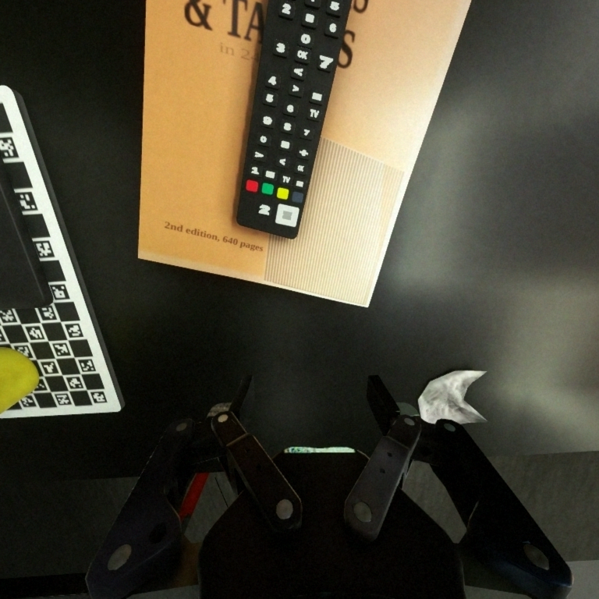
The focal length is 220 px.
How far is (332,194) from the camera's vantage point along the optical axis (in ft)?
0.510

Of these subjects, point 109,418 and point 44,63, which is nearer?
point 44,63

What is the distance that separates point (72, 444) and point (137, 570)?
0.324m

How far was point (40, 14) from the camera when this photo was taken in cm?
15.8

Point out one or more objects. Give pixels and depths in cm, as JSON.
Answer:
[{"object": "crumpled tissue", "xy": [452, 391], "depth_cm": 24.0}, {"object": "checkerboard calibration board", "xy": [90, 383], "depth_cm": 23.4}, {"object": "black remote control", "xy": [291, 136], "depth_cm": 13.3}]

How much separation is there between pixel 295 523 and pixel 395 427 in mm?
67

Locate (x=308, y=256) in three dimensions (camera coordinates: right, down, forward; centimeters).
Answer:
(0.7, -3.3, 16.7)

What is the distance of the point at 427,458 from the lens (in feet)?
0.368

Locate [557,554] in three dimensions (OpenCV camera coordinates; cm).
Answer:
(7.7, 7.6, 6.5)

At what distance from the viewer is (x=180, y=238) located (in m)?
0.160

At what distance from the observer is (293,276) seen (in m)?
0.171

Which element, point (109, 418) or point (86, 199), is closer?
point (86, 199)

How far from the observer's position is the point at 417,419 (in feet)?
0.399

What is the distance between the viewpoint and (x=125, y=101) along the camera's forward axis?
0.172 metres

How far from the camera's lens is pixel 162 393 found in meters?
0.247

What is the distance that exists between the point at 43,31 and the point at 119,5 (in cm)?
6.1

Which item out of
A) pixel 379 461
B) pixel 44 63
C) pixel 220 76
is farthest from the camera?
pixel 44 63

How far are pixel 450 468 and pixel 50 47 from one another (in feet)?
1.272
